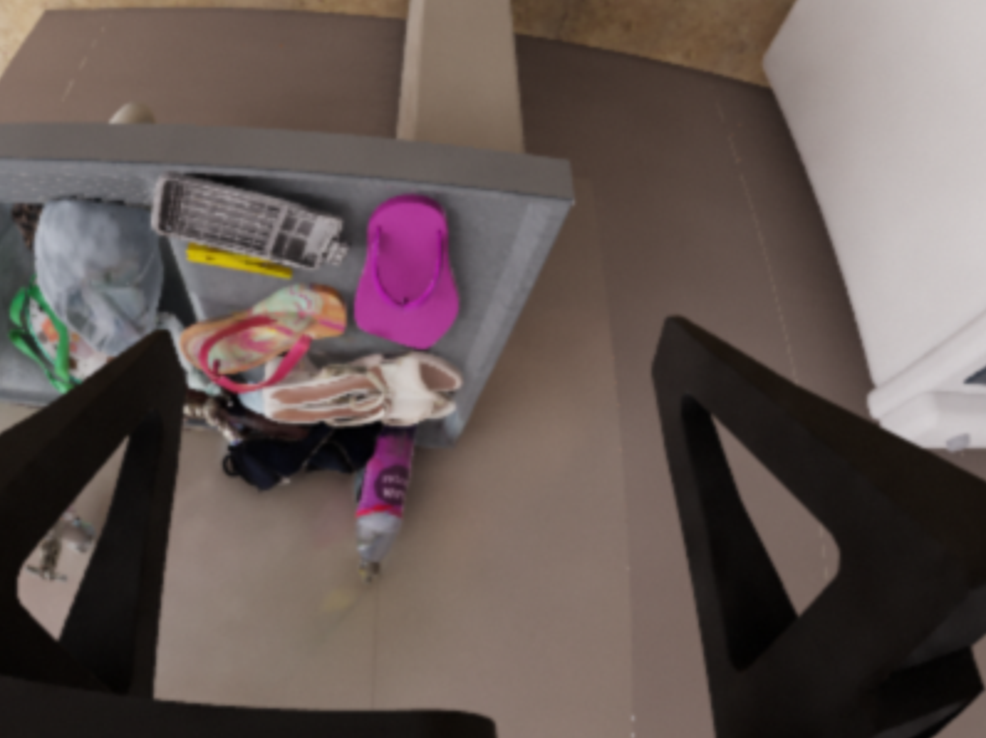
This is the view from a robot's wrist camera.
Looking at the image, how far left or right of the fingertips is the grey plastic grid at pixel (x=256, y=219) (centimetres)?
12.4 centimetres left.
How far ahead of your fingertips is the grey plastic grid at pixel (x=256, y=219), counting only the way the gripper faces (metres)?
0.375 metres.
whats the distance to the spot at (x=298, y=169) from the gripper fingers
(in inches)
14.8 inches.
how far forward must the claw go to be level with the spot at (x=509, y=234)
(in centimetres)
38.0 centimetres.
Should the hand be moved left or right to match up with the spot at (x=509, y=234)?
Right.
